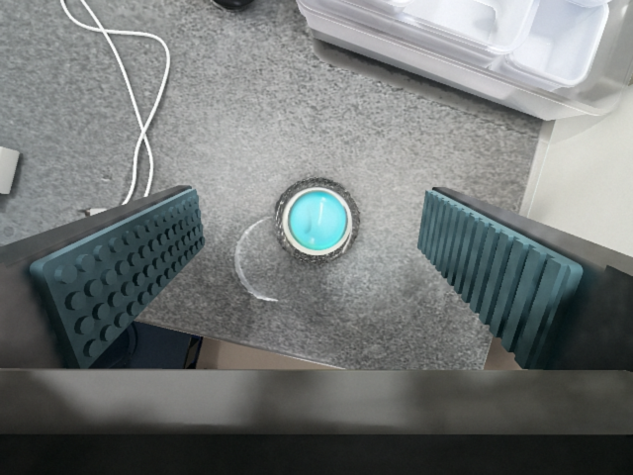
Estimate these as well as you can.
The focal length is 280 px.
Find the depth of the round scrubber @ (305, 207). ~24.3 centimeters
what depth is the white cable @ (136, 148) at ~27.9 centimeters
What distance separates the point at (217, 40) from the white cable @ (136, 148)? ~13.7 centimeters
